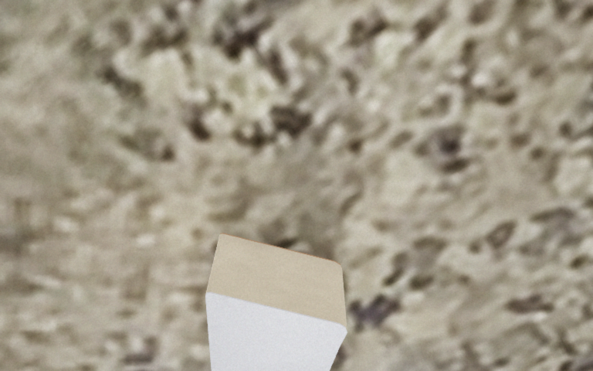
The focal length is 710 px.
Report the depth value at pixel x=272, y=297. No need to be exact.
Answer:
~0.11 meters
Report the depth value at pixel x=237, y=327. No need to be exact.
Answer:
~0.11 meters
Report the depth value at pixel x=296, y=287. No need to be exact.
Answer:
~0.11 meters
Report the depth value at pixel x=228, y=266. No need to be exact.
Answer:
~0.11 meters
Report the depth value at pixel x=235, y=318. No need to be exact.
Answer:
~0.11 meters
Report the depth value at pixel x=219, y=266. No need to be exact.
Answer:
~0.11 meters
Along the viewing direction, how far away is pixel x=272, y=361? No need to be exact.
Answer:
~0.11 meters
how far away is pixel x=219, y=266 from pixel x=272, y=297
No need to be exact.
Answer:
~0.01 meters
